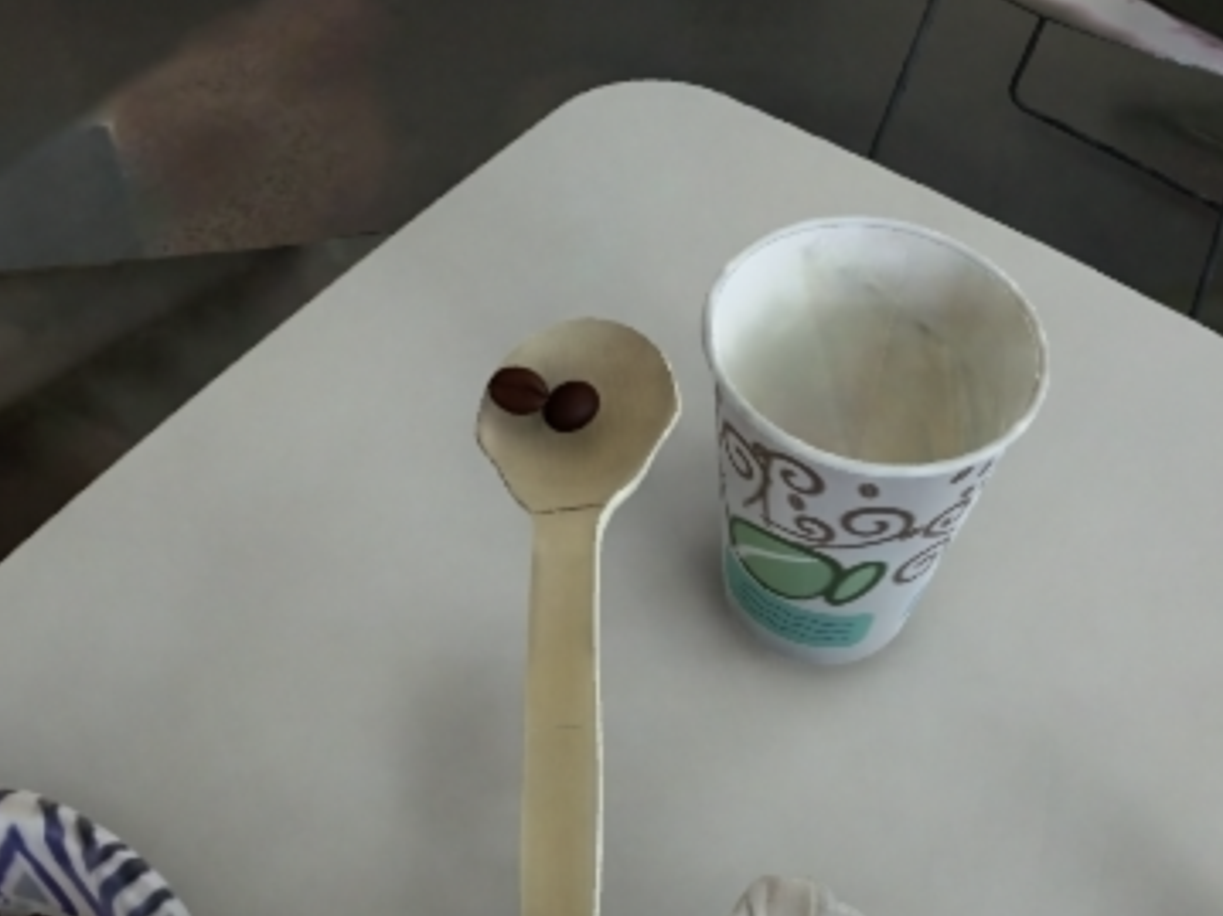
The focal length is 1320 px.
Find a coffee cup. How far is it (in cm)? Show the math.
Position in the image: (918, 393)
Edge pixels: (863, 215), (901, 626)
Size in the image = √((901 - 863)² + (626 - 215)²) = 413 px
Real size ≈ 12.0 cm
Depth = focal length × real size / size in the image = 1320 × 12.0 / 413 = 38.4 cm
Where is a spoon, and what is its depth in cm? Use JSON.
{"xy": [560, 808], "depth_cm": 16.9}
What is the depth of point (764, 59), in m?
1.871
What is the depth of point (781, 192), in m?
0.531
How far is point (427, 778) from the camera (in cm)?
36.5
